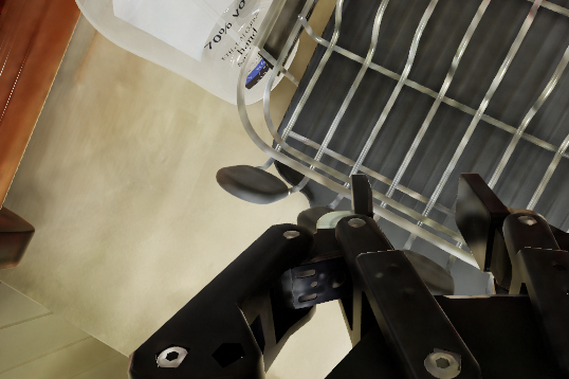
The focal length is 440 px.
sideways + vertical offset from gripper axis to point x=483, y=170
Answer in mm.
right by 86, down by 54

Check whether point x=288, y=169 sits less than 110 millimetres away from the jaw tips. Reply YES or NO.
NO

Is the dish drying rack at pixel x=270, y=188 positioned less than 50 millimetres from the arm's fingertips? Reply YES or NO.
NO

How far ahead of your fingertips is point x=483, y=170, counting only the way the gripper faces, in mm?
158

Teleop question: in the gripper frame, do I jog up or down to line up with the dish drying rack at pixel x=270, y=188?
down

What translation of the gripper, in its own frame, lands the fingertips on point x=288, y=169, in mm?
left by 69, down by 64, forward by 188

